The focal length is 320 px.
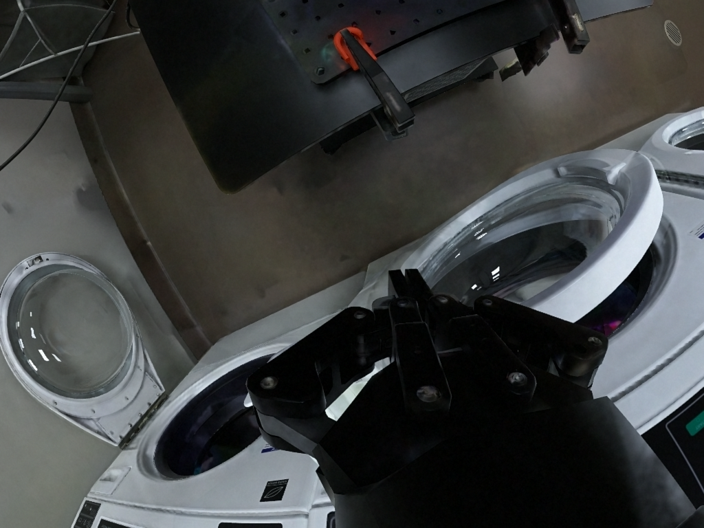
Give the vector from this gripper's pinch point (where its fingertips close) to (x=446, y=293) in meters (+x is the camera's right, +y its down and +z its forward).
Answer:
(0.017, 0.002, -0.030)

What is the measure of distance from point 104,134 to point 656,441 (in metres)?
1.804

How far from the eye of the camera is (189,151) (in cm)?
106.8

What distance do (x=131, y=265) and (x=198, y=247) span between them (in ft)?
0.973

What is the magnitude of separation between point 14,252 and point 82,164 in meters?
0.534

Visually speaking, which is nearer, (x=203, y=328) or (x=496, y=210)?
(x=496, y=210)

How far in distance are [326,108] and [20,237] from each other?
42.73 inches

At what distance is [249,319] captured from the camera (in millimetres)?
1249

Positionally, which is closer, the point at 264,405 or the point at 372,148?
the point at 264,405

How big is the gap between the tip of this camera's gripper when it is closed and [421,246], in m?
0.501

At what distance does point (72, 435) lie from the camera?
0.568 metres

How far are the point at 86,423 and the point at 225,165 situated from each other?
0.808m

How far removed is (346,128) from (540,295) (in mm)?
785

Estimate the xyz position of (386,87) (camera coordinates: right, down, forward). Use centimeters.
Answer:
(2.7, -13.8, 22.5)

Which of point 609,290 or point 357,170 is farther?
point 357,170

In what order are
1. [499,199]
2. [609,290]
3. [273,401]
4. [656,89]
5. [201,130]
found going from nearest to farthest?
[273,401] < [609,290] < [201,130] < [499,199] < [656,89]

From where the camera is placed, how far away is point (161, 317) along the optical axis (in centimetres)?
112.6

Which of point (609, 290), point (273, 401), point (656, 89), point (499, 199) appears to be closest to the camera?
point (273, 401)

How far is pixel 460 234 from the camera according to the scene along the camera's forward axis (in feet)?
2.173

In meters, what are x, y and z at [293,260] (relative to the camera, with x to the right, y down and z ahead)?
(-0.212, -0.014, 1.148)

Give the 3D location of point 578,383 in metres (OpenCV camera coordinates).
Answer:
(0.076, 0.040, 0.084)

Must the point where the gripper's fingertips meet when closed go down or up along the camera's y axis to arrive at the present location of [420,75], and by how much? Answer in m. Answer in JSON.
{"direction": "up", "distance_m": 0.186}

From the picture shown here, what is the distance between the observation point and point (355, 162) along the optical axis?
1.020m

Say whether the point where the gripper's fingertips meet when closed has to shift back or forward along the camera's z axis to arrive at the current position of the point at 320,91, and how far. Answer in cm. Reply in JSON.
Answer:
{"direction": "forward", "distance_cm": 9.8}

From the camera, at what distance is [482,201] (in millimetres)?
653

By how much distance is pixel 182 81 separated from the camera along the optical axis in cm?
28.1

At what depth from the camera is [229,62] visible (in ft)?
0.889
